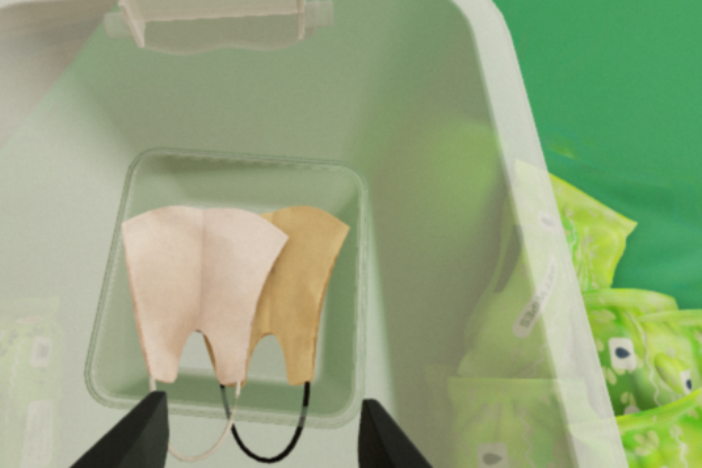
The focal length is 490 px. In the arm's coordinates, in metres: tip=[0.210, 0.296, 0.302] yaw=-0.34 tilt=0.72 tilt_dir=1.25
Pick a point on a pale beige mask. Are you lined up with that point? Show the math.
Pale beige mask: pixel (217, 300)
Going straight down, the gripper lands at: (280, 385)
Error right in the picture ≈ -0.041 m
Error up in the picture ≈ 0.048 m
Picture right, in the arm's axes = (cos(yaw), sin(yaw)) = (cos(-0.34), sin(-0.34)) = (0.943, -0.333)
Picture up, in the arm's axes = (-sin(yaw), cos(yaw)) = (0.333, 0.943)
Move = error right · picture right + error up · picture up = -0.041 · (0.943, -0.333) + 0.048 · (0.333, 0.943) = (-0.023, 0.059) m
New position = tip + move = (0.210, 0.296) + (-0.023, 0.059) = (0.187, 0.355) m
Distance to move = √((-0.023)² + 0.059²) = 0.063 m
Lined up (within 0.02 m)? 0.063 ≥ 0.02, so no
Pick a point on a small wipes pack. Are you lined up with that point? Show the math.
Small wipes pack: pixel (679, 369)
Going straight down, the gripper lands at: (280, 385)
Error right in the picture ≈ 0.227 m
Error up in the picture ≈ 0.018 m
Picture right, in the arm's axes = (cos(yaw), sin(yaw)) = (cos(-0.34), sin(-0.34)) = (0.943, -0.333)
Picture up, in the arm's axes = (-sin(yaw), cos(yaw)) = (0.333, 0.943)
Move = error right · picture right + error up · picture up = 0.227 · (0.943, -0.333) + 0.018 · (0.333, 0.943) = (0.220, -0.059) m
New position = tip + move = (0.210, 0.296) + (0.220, -0.059) = (0.430, 0.237) m
Distance to move = √(0.220² + (-0.059)²) = 0.228 m
Lined up (within 0.02 m)? 0.228 ≥ 0.02, so no
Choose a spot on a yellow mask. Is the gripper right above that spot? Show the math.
Yellow mask: pixel (297, 315)
Going straight down, the gripper lands at: (280, 385)
Error right in the picture ≈ 0.009 m
Error up in the picture ≈ 0.040 m
Picture right, in the arm's axes = (cos(yaw), sin(yaw)) = (cos(-0.34), sin(-0.34)) = (0.943, -0.333)
Picture up, in the arm's axes = (-sin(yaw), cos(yaw)) = (0.333, 0.943)
Move = error right · picture right + error up · picture up = 0.009 · (0.943, -0.333) + 0.040 · (0.333, 0.943) = (0.022, 0.035) m
New position = tip + move = (0.210, 0.296) + (0.022, 0.035) = (0.232, 0.331) m
Distance to move = √(0.022² + 0.035²) = 0.041 m
Lined up (within 0.02 m)? 0.041 ≥ 0.02, so no
